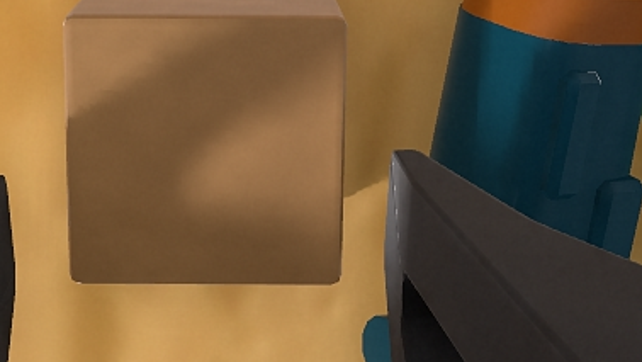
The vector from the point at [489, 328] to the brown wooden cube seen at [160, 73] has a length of 6.0 centimeters.
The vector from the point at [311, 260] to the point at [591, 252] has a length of 5.5 centimeters.
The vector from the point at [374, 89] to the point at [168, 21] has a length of 4.2 centimeters.
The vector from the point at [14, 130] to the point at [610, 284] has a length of 10.4 centimeters.
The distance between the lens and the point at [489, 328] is 10.0 centimeters.
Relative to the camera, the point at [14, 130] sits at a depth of 18.1 centimeters.
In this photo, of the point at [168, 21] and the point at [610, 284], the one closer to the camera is the point at [610, 284].
